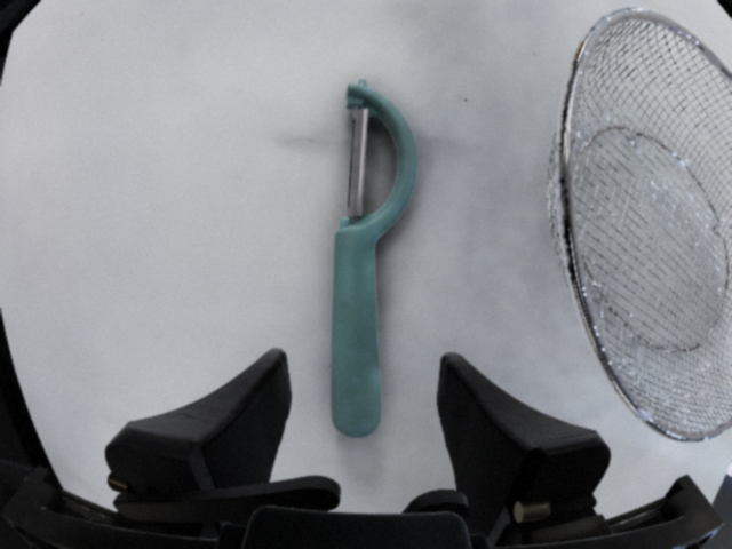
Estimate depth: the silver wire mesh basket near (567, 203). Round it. It's roughly 10 cm from the lens.
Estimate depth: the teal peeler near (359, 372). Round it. It's roughly 15 cm from the lens.
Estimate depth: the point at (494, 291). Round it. It's roughly 17 cm from the lens.
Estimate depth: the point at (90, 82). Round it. It's roughly 13 cm from the lens.
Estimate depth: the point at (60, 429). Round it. It's roughly 15 cm from the lens.
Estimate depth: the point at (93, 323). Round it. It's roughly 15 cm from the lens.
